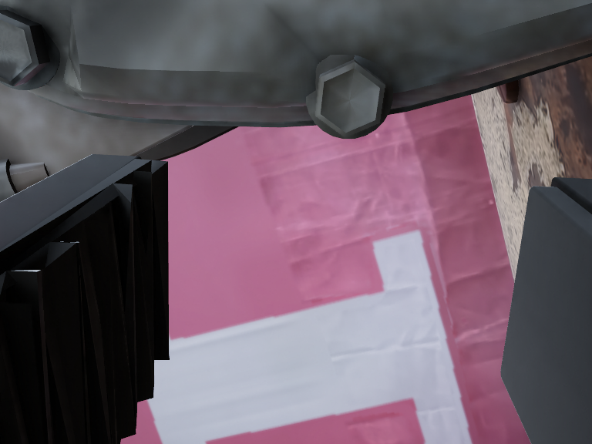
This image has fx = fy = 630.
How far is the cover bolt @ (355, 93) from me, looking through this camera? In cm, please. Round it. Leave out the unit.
11

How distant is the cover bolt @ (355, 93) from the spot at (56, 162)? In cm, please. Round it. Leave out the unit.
8

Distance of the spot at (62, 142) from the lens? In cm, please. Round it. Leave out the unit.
15

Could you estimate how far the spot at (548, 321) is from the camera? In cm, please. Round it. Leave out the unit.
7

